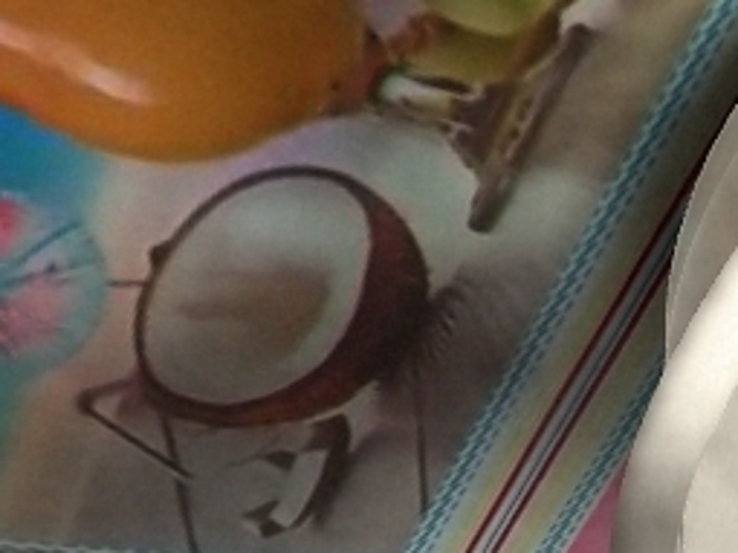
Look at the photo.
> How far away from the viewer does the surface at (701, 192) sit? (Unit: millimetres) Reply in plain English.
Approximately 130 millimeters.
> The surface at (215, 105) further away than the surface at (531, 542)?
no
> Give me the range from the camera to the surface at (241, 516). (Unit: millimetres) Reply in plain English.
Its depth is about 161 millimeters.
